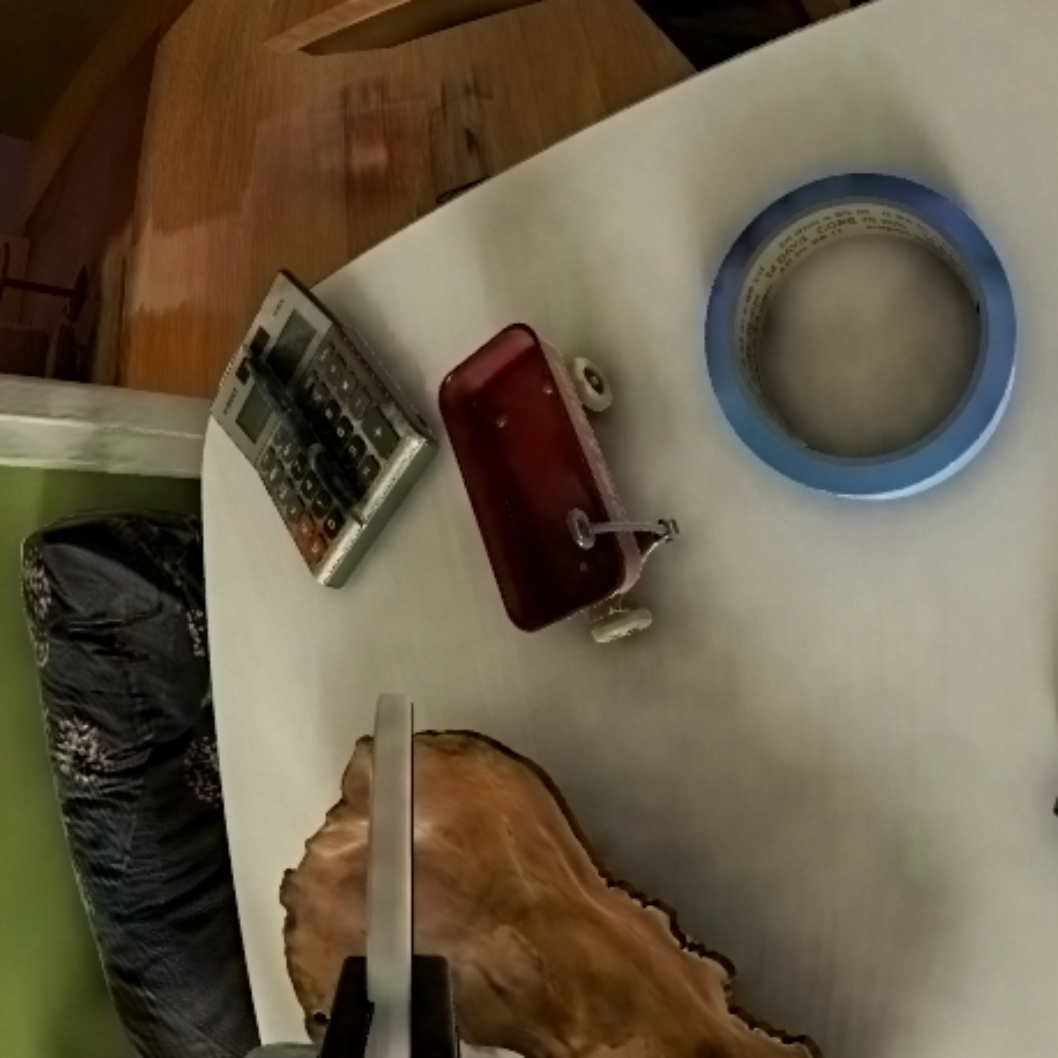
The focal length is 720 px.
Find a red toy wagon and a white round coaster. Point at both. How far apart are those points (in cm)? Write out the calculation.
Red toy wagon: at (537, 458), depth ≈ 25.2 cm
White round coaster: at (386, 786), depth ≈ 11.9 cm
Difference in the image plane ≈ 7.9 cm
Depth difference = 25.2 - 11.9 = 13.3 cm
Distance = sqrt(difference in the image plane^2 + depth difference^2) = sqrt(7.9^2 + 13.3^2) = 15.5 cm
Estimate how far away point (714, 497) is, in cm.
22.9
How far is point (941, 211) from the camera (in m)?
0.152
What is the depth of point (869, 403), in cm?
19.1
